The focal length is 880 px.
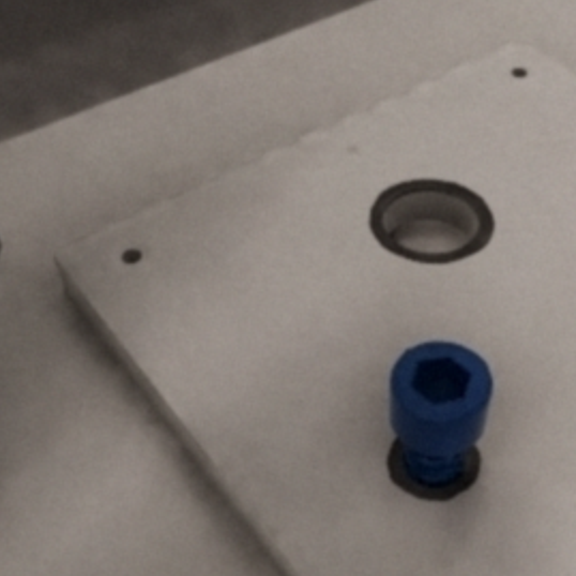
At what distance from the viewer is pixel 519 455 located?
0.390 feet

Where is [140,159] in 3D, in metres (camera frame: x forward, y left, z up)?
(0.183, 0.029, 0.026)

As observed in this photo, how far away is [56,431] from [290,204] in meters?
0.055

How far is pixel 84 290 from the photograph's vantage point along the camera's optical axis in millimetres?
146

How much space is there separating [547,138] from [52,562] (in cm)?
11.4

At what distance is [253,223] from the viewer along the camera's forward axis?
155mm

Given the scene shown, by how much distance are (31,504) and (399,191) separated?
80mm

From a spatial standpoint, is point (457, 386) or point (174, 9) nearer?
point (174, 9)

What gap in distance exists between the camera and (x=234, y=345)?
0.136 metres

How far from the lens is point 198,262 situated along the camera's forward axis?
0.489ft

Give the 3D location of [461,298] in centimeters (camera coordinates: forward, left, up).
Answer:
(14.0, -2.8, -0.2)

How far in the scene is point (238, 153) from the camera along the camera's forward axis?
0.599 ft

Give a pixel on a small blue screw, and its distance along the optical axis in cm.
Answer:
[435,427], 10.3 cm

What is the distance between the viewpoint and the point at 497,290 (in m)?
0.140

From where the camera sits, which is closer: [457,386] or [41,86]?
[41,86]

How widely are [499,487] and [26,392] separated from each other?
0.248ft

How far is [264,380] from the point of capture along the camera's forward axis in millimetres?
131
